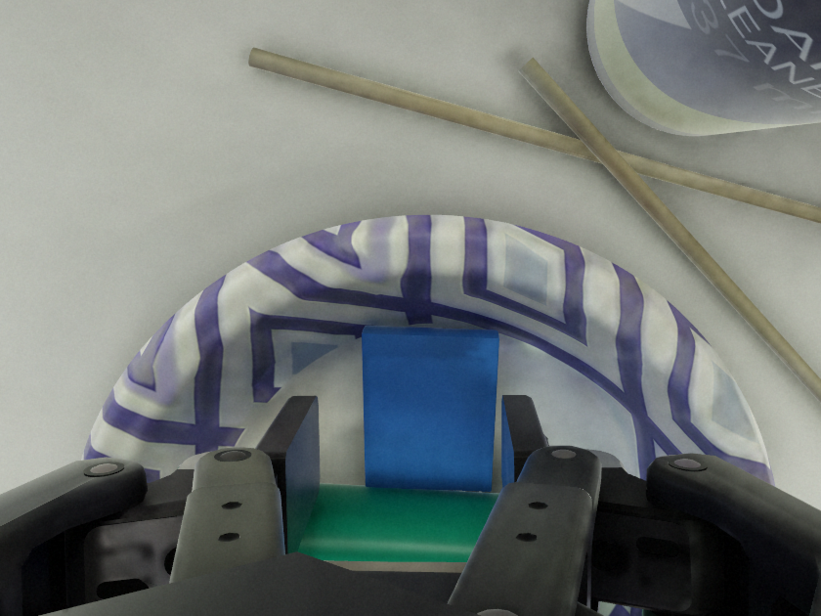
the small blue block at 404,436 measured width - 2.9 cm
